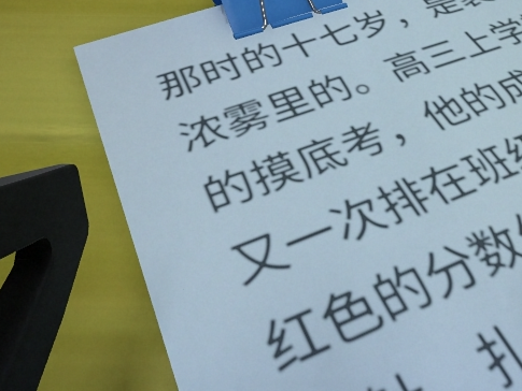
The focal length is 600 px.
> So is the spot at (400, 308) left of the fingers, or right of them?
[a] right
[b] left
[a]
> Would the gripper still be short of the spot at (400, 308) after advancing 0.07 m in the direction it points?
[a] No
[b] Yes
[a]
